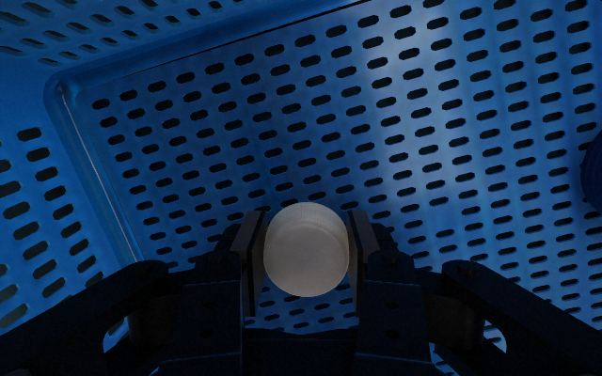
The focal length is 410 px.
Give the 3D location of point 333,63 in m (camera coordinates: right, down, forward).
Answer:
(0.012, -0.047, 0.155)

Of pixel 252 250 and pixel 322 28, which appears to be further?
pixel 322 28

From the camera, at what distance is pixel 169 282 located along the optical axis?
0.108 metres

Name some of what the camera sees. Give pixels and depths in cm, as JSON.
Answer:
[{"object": "blue basket", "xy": [97, 197], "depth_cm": 17.2}]

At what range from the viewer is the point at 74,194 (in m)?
0.163

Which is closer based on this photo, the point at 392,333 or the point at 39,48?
the point at 392,333

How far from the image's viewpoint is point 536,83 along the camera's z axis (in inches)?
6.06

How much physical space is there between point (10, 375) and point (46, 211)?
0.094 metres

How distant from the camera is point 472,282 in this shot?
0.097 meters

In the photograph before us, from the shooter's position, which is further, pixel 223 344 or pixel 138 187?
pixel 138 187

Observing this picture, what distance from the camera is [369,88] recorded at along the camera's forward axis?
0.515 feet

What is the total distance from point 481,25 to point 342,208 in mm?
88

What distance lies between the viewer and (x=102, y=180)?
17.2cm

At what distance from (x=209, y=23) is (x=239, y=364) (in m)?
0.121

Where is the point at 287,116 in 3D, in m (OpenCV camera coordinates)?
(-0.005, -0.028, 0.161)

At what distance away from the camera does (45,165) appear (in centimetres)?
15.3

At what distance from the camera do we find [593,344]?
76 millimetres

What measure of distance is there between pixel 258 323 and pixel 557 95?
0.160 meters
